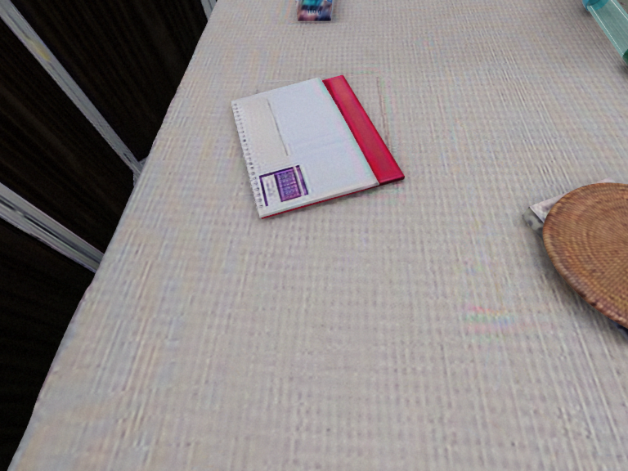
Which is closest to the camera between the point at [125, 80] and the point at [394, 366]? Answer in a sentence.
From the camera's viewpoint, the closer of the point at [125, 80] and the point at [394, 366] is the point at [394, 366].
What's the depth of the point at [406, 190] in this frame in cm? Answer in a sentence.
In this image, the depth of the point at [406, 190] is roughly 35.6cm.
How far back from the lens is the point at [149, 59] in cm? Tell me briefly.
The depth at the point at [149, 59] is 110.4cm.
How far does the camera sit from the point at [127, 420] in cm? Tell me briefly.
The camera is separated from the point at [127, 420] by 25.8cm.
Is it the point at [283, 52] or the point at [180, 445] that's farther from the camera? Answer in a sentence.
Of the point at [283, 52] and the point at [180, 445], the camera is farther from the point at [283, 52].
